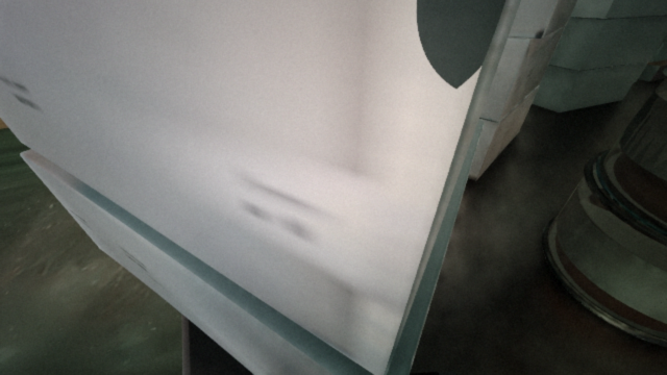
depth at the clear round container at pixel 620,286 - 14.5 centimeters
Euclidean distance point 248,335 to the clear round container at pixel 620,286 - 19.9 centimeters
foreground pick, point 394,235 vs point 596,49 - point 394,235
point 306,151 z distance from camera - 2.5 centimeters
